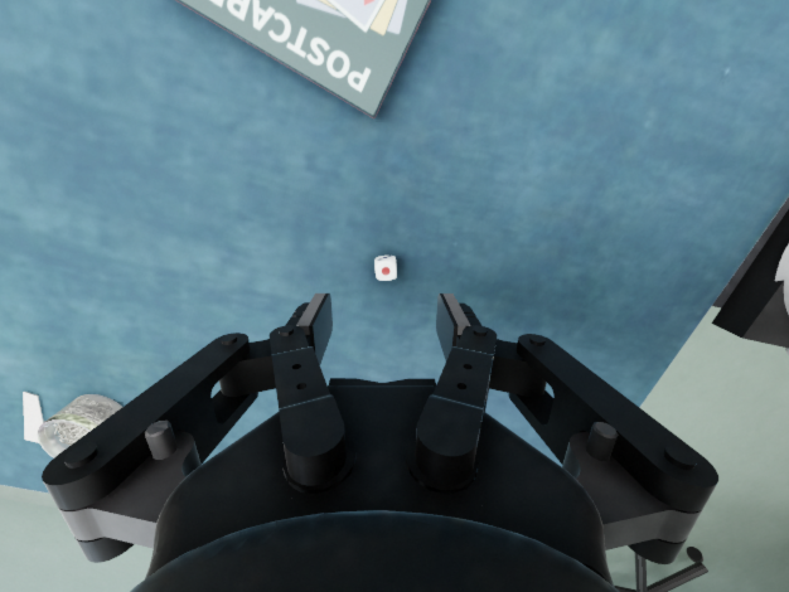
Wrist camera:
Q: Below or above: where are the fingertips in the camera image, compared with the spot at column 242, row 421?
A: Above.
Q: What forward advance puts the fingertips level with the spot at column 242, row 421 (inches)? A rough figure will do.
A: Around 4 in.
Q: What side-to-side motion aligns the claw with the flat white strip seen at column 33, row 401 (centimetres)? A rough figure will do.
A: Left by 35 cm.
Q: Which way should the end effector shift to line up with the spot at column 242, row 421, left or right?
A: Left.
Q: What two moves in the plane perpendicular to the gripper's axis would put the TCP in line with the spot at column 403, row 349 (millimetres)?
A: Right by 17 mm / down by 90 mm.
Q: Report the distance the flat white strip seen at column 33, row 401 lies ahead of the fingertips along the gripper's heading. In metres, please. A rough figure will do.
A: Around 0.11 m.
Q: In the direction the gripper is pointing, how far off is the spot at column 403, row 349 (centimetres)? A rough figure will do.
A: Around 11 cm.
